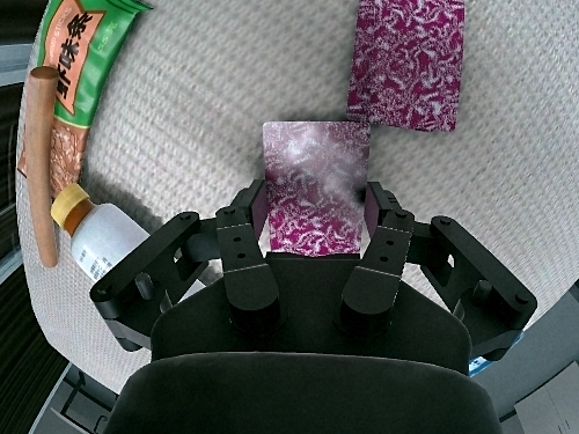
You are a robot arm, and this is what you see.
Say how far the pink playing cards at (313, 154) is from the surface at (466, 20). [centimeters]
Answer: 12.9 cm
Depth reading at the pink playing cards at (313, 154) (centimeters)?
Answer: 13.9 cm
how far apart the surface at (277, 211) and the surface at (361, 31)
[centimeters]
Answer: 11.3 cm
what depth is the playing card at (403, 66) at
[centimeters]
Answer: 12.6 cm
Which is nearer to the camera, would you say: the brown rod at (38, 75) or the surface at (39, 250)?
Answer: The brown rod at (38, 75)
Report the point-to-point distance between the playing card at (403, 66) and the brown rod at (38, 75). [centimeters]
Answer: 23.6 cm
